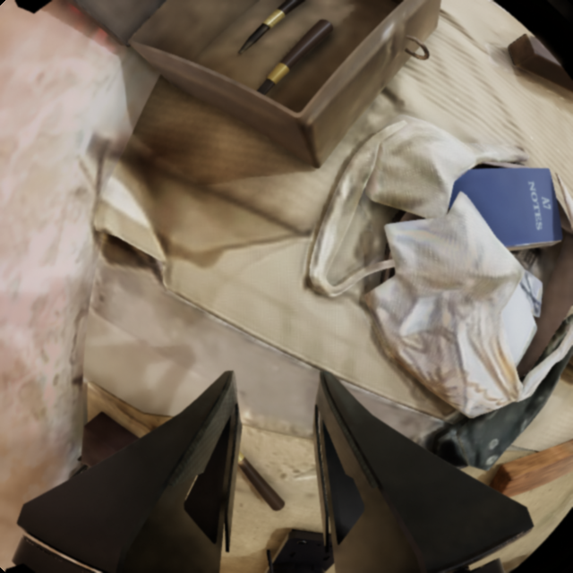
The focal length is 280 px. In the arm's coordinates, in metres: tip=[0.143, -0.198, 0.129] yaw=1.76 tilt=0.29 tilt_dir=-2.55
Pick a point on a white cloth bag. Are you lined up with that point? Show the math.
White cloth bag: pixel (458, 320)
Going straight down, the gripper lands at: (292, 321)
Error right in the picture ≈ 0.101 m
Error up in the picture ≈ 0.009 m
Picture right, in the arm's axes = (cos(yaw), sin(yaw)) = (cos(1.76), sin(1.76)) = (-0.188, 0.982)
Picture up, in the arm's axes = (-sin(yaw), cos(yaw)) = (-0.982, -0.188)
Move = error right · picture right + error up · picture up = 0.101 · (-0.188, 0.982) + 0.009 · (-0.982, -0.188) = (-0.028, 0.097) m
New position = tip + move = (0.143, -0.198) + (-0.028, 0.097) = (0.115, -0.101) m
Distance to move = √((-0.028)² + 0.097²) = 0.101 m
Lined up (within 0.02 m)? 0.101 ≥ 0.02, so no
